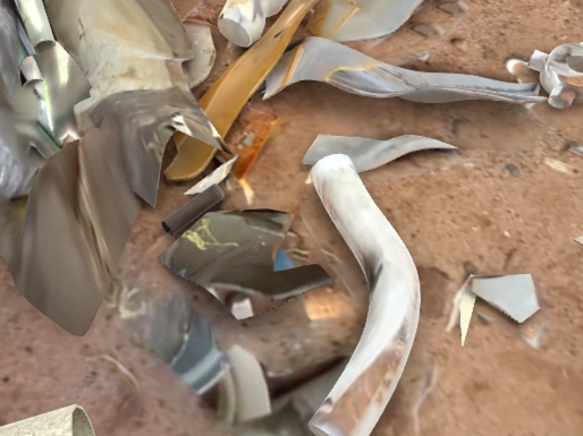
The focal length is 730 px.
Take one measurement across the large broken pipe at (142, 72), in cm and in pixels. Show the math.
Real size ≈ 12.4 cm
Endpoints: (89, 93), (193, 54)
Size in the image = √((193 - 89)² + (93 - 54)²) = 111 px
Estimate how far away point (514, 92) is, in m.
0.758
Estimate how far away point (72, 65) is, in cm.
77.5
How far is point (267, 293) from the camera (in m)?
0.609
